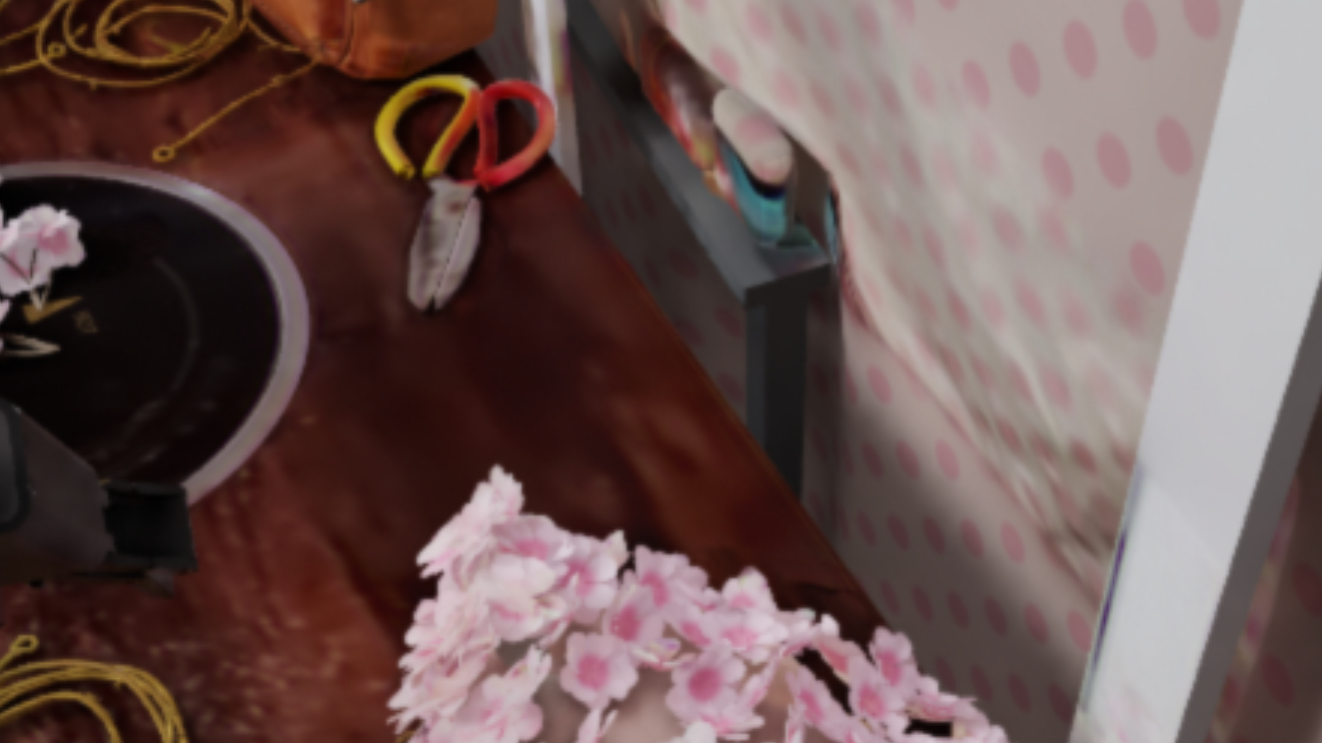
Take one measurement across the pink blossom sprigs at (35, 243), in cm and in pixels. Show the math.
Physical size ≈ 5.5 cm
Edge pixels: (35, 207), (35, 302)
Apparent size = 302 - 207 = 95 px
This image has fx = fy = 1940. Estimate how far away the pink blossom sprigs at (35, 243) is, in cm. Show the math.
Distance from the camera = focal length × physical size / apparent size = 1940 × 5.5 / 95 = 112.3 cm
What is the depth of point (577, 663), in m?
0.839
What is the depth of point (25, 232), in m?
1.083
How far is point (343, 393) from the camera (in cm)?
107.3
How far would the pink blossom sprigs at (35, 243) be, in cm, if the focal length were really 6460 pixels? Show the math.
Distance from the camera = focal length × physical size / apparent size = 6460 × 5.5 / 95 = 374.0 cm
